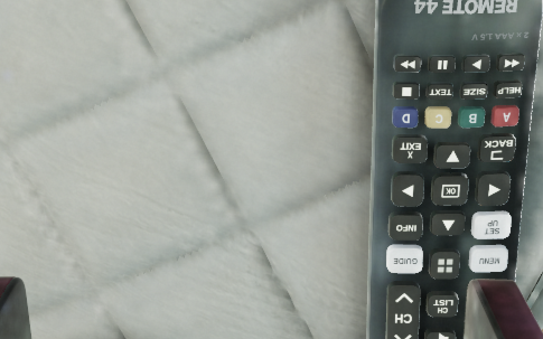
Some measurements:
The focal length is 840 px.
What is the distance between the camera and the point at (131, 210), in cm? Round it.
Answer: Around 25 cm.
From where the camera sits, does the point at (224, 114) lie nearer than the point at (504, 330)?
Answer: no
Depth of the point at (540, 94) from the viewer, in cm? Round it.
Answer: It's about 24 cm away.
